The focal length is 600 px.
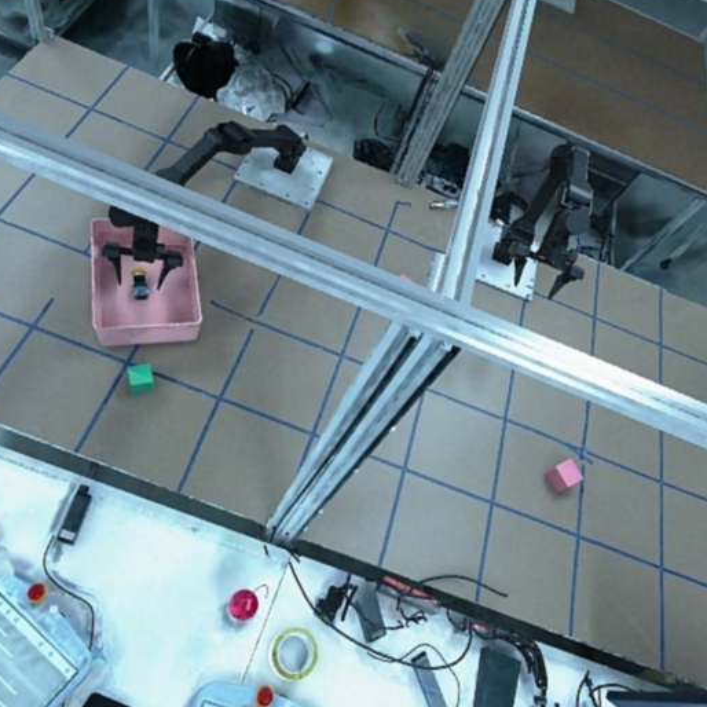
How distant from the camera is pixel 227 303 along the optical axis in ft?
5.232

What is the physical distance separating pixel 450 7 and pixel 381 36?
45.9 centimetres

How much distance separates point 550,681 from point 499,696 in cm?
16.0

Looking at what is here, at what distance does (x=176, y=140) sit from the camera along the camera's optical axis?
1.810m

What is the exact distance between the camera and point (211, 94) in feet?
9.460

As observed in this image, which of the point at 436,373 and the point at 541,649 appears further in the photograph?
the point at 541,649

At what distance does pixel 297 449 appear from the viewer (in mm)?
1459

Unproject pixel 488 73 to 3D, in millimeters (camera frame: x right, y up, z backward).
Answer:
(551, 1139, -2396)

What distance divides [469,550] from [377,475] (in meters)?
0.282

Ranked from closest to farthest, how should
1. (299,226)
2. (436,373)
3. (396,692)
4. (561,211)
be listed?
(436,373) < (396,692) < (561,211) < (299,226)

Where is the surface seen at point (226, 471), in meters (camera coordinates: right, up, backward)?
(-0.293, -0.270, -1.391)

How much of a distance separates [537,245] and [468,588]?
44.18 inches

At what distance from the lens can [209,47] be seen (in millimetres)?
2942

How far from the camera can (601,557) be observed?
5.028 ft

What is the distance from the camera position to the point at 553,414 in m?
1.698

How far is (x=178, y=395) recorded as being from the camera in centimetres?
144.4

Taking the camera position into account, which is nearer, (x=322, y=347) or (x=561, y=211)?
(x=561, y=211)
